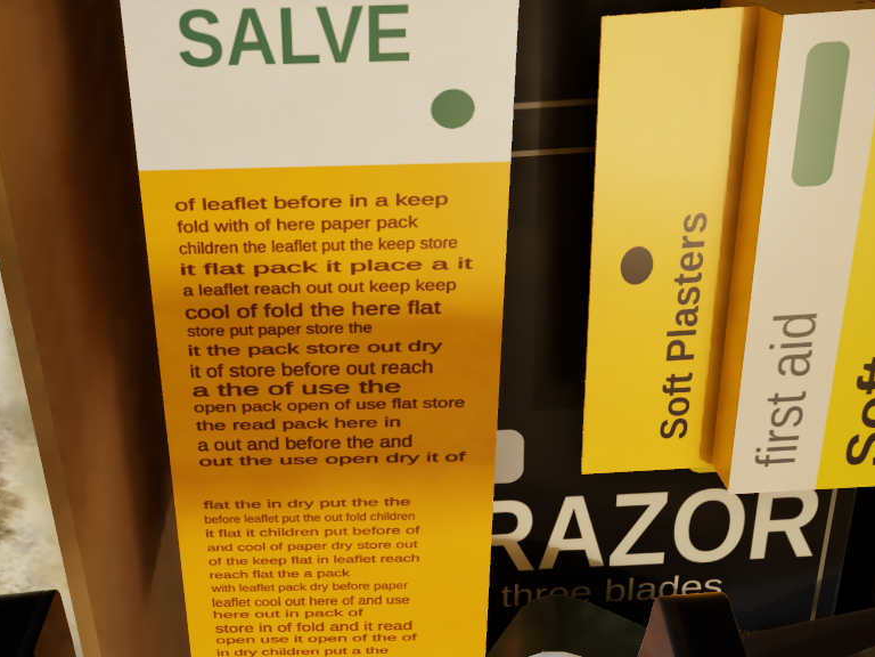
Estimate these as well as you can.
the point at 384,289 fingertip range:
44 mm
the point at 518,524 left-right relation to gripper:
right
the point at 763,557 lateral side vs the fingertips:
right
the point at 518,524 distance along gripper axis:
67 mm
